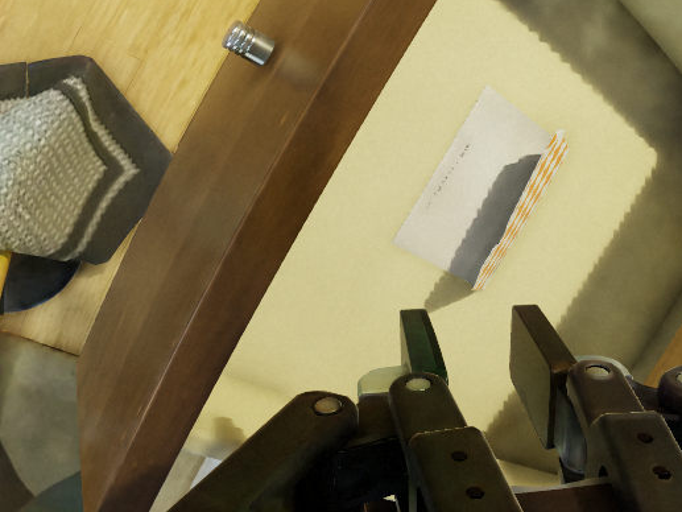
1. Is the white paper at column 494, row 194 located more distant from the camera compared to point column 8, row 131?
Nope.
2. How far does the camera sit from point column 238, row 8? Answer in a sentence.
Along the camera's viewing axis, point column 238, row 8 is 118.3 centimeters out.
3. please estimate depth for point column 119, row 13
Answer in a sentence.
The depth at point column 119, row 13 is 110.6 centimeters.
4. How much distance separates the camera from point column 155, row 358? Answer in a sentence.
Point column 155, row 358 sits 20.3 centimeters from the camera.
